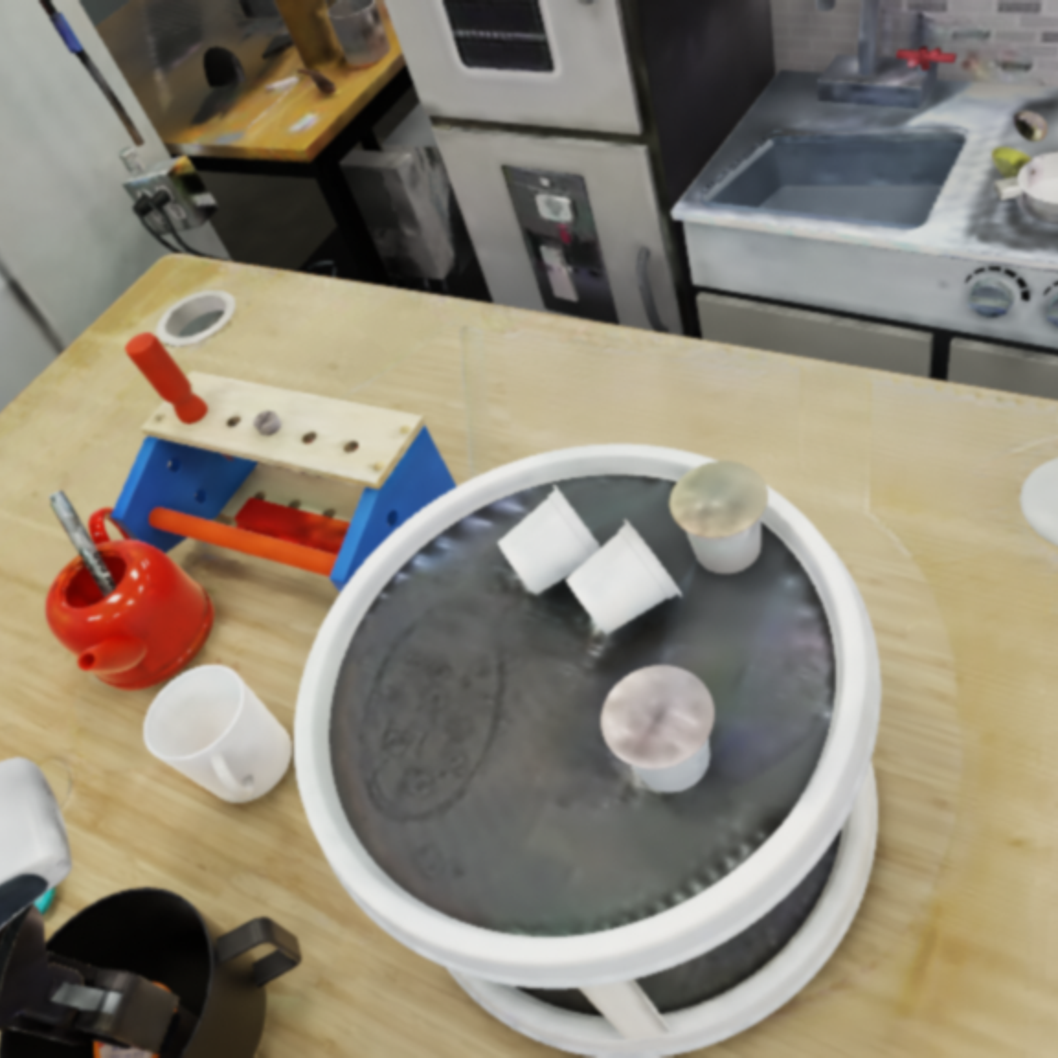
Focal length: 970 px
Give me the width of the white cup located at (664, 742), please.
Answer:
5.7 cm
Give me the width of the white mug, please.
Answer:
7.0 cm
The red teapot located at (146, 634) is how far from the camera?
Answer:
75.4 cm
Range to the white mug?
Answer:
71.3 cm
